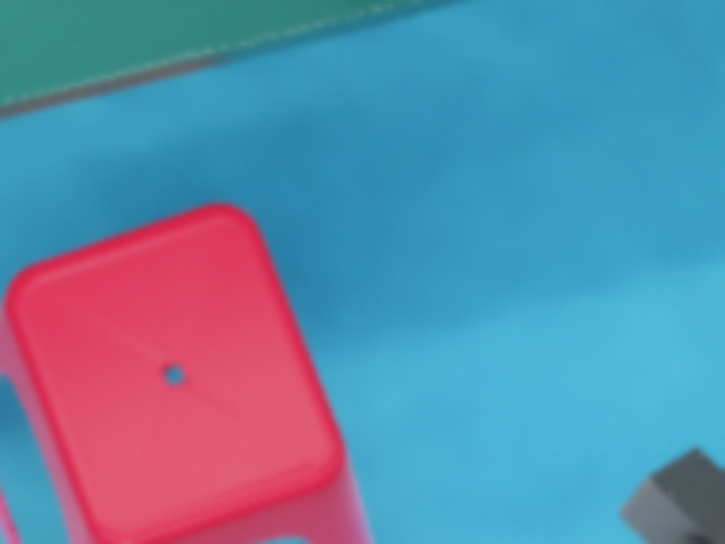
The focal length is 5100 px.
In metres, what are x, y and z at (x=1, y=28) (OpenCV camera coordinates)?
(-0.298, -0.201, 4.203)

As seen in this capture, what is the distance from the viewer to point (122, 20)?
13.812 ft

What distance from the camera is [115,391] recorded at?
430.8 centimetres

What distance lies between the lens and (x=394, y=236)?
15.910 feet

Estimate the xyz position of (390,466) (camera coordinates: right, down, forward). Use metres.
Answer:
(0.027, 0.182, 4.768)

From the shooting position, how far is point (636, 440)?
4.79 m

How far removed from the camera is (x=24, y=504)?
4741 millimetres

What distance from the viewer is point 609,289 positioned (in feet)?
15.88

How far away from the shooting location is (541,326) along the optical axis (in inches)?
189.90

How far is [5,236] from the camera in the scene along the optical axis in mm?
4833

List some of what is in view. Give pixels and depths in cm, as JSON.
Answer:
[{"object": "red stool", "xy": [66, 319], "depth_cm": 432.9}]
